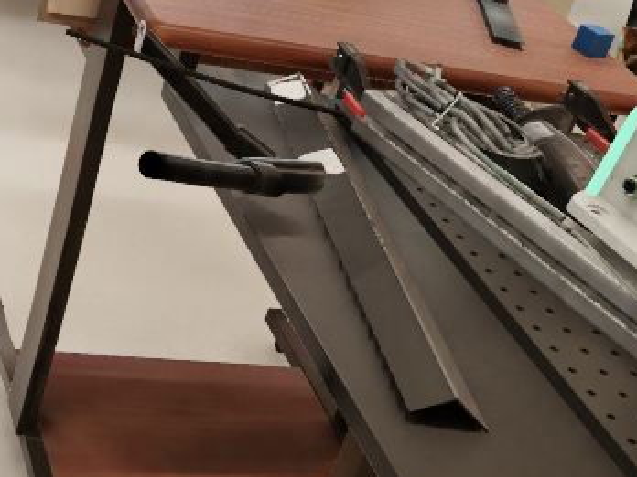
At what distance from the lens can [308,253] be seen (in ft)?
3.196

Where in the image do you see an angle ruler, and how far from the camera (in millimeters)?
[496,17], 1593 millimeters

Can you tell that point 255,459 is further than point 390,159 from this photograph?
Yes

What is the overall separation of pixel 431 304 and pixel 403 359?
0.114m

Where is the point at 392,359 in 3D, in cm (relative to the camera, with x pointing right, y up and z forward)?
(4.7, -7.7, 85.5)

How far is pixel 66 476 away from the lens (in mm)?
1728

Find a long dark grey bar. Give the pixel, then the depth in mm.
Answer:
(376, 253), 965 mm

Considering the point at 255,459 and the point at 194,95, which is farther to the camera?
the point at 255,459

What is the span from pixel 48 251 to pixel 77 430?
0.274 meters

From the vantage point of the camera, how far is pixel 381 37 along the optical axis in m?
1.437

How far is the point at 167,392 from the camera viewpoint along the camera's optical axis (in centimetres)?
197.8

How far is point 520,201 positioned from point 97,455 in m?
0.927

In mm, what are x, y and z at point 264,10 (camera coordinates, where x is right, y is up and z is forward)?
(-57, 234, 1404)

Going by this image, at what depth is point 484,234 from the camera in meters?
1.060

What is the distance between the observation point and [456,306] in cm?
97.0

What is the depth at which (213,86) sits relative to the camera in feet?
3.985

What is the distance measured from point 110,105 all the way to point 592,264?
75.6 cm

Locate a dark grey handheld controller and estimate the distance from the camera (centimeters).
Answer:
(561,159), 117.0 centimeters

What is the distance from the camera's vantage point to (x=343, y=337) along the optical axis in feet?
2.886

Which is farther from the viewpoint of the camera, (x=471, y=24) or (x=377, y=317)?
(x=471, y=24)
